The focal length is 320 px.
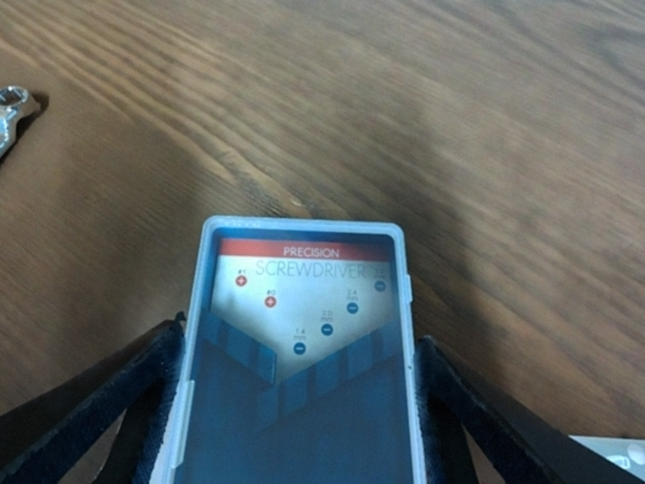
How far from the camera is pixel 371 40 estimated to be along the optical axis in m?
0.233

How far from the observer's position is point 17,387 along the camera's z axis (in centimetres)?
13.7

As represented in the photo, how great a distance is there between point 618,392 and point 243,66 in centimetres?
28.2

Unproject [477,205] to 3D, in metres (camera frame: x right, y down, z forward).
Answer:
(0.091, -0.022, 0.193)

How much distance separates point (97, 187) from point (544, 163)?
0.886ft

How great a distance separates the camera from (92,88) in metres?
0.196

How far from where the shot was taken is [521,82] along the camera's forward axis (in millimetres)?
231

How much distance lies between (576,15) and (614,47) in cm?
3.8

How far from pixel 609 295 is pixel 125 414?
0.229 meters

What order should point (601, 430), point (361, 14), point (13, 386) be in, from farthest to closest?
point (361, 14) > point (601, 430) > point (13, 386)

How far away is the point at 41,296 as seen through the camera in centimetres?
15.1

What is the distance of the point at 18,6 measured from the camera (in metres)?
0.215

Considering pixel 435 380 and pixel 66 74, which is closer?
pixel 435 380

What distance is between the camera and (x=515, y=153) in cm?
20.9

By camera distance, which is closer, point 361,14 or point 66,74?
point 66,74

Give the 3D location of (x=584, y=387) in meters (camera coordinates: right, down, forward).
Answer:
(0.127, 0.071, 0.163)

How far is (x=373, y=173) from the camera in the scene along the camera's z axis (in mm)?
194

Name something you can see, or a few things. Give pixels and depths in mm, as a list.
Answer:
- silver wrench (5, 125): 171 mm
